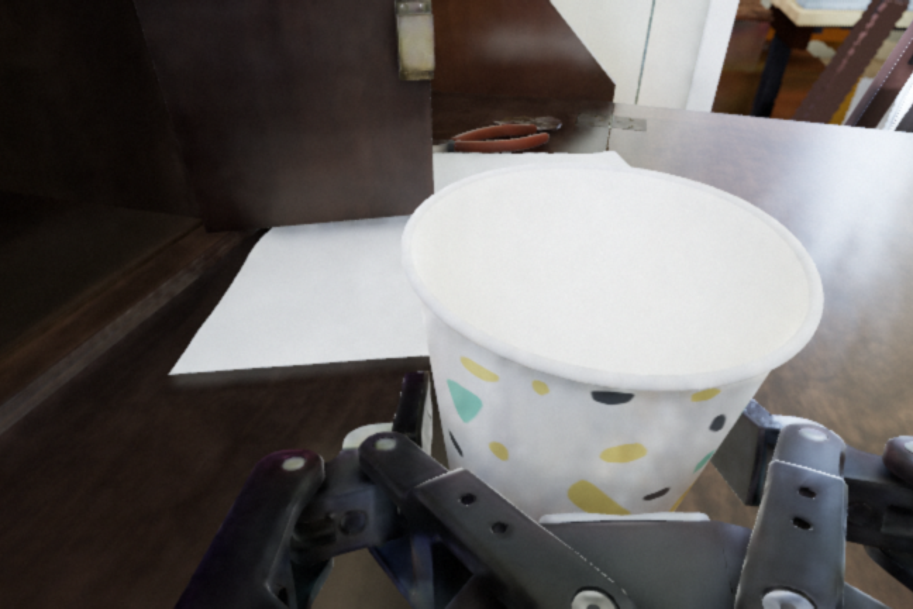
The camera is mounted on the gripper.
Input: Which one's closer to my fingers, the coffee cup located at 567,296 or the side cutters located at 464,140? Reply in plain English.
Output: Of the coffee cup located at 567,296 and the side cutters located at 464,140, the one with less distance to the fingertips is the coffee cup.
Input: Determine whether pixel 181,477 is positioned to the right of the gripper in the frame. Yes or no?
Output: no
Input: How far ahead of your fingertips is pixel 181,477, counting only the way the gripper faces? Reply in plain English.
Output: Ignoring sideways offset, pixel 181,477 is ahead of the fingertips along the gripper's axis by 18 mm.
Input: Please state the horizontal and vertical adjustment that aligns the gripper's axis with pixel 123,92. Reply in plain English.
Output: Lining up the fingers on pixel 123,92 means moving them 230 mm left and 101 mm up.
Input: Looking down the gripper's axis, how far ahead of the tips is pixel 123,92? Reply in plain English.
Output: To be level with pixel 123,92, the gripper must still advance 190 mm.
Input: To point my fingers straight at pixel 181,477, up or down in my image? Reply in plain English.
Output: From the wrist cam's viewpoint, getting the tool on pixel 181,477 means going down.
Input: Which vertical adjustment, up or down in the camera picture, aims the jaws straight at pixel 193,3? Reply in plain English.
Output: For the jaws to point directly at pixel 193,3, the camera frame direction is up.
